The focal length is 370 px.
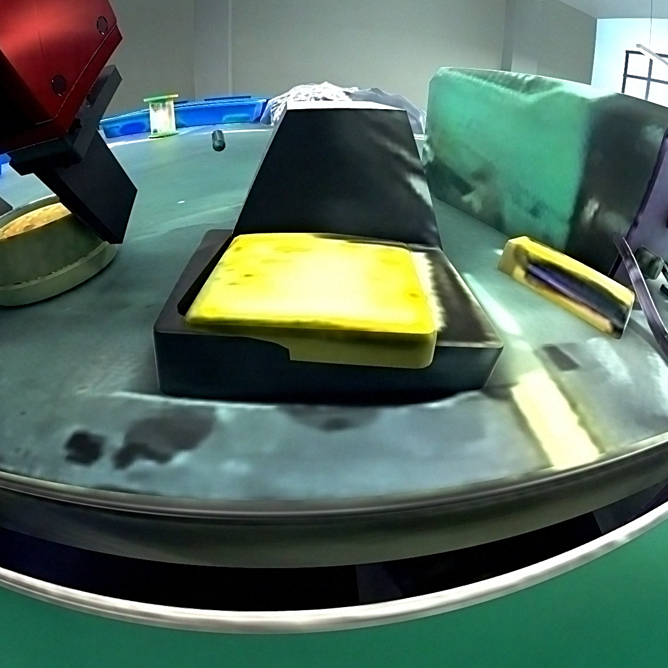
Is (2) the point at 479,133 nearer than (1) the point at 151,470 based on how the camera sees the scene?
No

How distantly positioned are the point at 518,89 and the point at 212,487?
0.232m

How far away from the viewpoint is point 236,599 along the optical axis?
61.2cm

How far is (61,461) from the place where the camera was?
69mm

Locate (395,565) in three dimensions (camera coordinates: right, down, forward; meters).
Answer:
(0.078, 0.285, 0.391)

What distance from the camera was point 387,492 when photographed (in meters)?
0.073

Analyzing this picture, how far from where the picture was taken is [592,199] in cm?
14.2

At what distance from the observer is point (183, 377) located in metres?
0.088

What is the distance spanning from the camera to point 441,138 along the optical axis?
22.8cm

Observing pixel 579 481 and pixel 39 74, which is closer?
pixel 39 74

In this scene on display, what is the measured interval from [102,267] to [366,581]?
65.9cm

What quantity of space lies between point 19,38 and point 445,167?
0.820 feet

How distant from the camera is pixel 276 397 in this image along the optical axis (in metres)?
0.093

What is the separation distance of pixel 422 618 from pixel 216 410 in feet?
0.218

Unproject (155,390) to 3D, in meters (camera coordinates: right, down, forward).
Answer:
(-0.048, 0.015, 0.091)

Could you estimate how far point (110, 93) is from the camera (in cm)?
8.1

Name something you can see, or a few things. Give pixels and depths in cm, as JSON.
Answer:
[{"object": "flanged cylinder", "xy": [167, 120], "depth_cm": 56.3}, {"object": "yellow sponge", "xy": [347, 306], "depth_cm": 8.9}]

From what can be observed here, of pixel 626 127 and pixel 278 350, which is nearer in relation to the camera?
pixel 278 350
